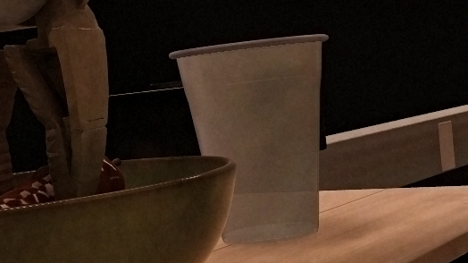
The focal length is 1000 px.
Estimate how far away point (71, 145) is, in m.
0.469
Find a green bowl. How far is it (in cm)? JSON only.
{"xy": [154, 239], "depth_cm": 42.7}
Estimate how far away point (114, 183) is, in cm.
53.1
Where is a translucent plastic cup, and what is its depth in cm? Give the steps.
Position in the image: (261, 106)
Edges: (248, 41), (270, 243)
Span in pixels = √((270 - 248)² + (243 - 41)²) = 203 px
True span ≈ 12.7 cm
Depth = focal length × true span / span in pixels = 1000 × 12.7 / 203 = 62.6 cm
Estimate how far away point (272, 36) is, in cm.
182.3
